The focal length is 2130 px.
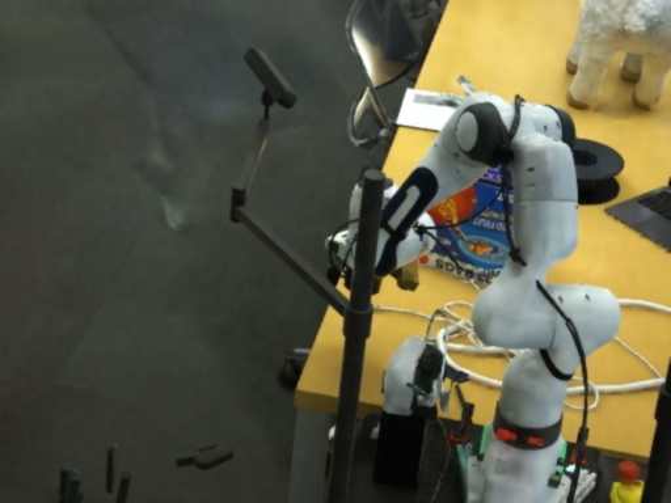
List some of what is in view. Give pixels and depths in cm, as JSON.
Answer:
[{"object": "curved thick white rope", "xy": [613, 387], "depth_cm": 416.7}]

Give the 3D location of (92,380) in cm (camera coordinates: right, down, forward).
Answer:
(-65.8, 34.9, 576.7)

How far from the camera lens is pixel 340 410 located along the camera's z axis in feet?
11.009

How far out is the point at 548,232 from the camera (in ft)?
11.687

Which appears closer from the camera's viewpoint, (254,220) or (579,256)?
(254,220)

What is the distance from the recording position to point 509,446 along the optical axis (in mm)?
3676

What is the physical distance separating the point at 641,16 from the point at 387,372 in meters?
1.533

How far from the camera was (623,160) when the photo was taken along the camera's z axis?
4.876m

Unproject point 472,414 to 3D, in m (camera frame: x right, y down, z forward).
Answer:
(0.256, 0.306, 3.992)

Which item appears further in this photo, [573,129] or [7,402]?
[7,402]

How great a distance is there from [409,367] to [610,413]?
550mm

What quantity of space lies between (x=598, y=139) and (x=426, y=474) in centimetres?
149.9

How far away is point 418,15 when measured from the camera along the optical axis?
582.4 centimetres

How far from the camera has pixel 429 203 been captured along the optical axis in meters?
3.825

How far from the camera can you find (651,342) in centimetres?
434.4

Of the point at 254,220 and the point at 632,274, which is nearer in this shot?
the point at 254,220

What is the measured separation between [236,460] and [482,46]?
124.5 cm

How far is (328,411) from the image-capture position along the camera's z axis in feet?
13.423
